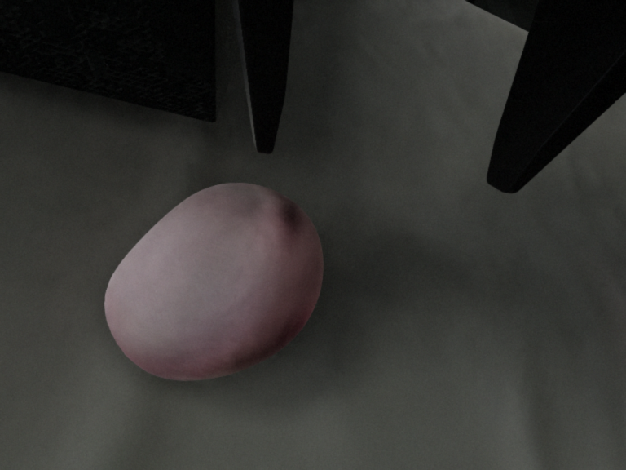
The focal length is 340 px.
(1) closest to cam between the pink egg located at x=242, y=297 and point x=440, y=77?
Options: the pink egg located at x=242, y=297 | point x=440, y=77
Solution: the pink egg located at x=242, y=297
(2) is point x=165, y=78 more distant from the lens than point x=318, y=37
Options: Yes | No
Solution: No
(3) Is point x=105, y=185 nearer the camera than point x=525, y=144, or is it the reverse?
Options: point x=525, y=144 | point x=105, y=185
Solution: point x=525, y=144
